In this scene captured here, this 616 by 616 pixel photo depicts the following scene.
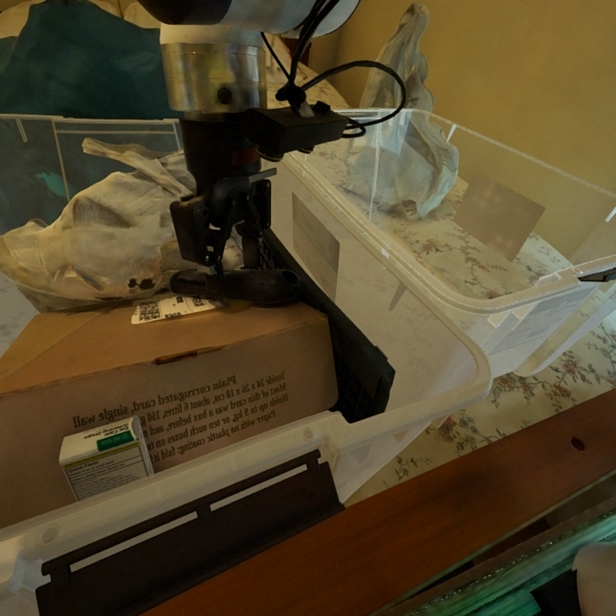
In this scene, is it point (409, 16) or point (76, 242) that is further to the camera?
point (409, 16)

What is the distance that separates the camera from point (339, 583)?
0.250m

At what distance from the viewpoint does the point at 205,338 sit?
32.5cm

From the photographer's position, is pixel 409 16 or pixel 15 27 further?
pixel 15 27

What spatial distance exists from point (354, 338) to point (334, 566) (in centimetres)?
17.8

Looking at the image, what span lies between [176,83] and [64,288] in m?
0.246

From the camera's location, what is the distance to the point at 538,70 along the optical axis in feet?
3.272

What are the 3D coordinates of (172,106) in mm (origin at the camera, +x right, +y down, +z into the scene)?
(-117, -174, 302)

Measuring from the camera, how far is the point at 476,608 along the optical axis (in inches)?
12.97

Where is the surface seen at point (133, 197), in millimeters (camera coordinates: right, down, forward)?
(-207, -131, 414)

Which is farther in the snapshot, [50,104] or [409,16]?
[409,16]

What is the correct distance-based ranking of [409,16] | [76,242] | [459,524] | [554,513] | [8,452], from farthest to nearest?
[554,513] > [409,16] > [76,242] > [459,524] > [8,452]

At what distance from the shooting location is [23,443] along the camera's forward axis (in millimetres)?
239

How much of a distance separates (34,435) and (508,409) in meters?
0.567

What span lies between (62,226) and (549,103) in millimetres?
1221

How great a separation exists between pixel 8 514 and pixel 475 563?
124.1 centimetres

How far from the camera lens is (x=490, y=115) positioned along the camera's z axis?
3.814ft

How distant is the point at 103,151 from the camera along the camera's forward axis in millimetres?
439

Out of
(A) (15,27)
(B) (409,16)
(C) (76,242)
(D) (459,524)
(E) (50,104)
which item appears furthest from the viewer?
(A) (15,27)

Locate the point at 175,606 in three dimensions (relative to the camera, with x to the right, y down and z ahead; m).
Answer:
(-0.087, 0.196, 0.229)

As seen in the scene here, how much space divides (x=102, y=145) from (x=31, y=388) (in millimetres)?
336

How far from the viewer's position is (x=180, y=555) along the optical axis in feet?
0.475

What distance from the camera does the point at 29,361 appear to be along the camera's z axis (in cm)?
28.3
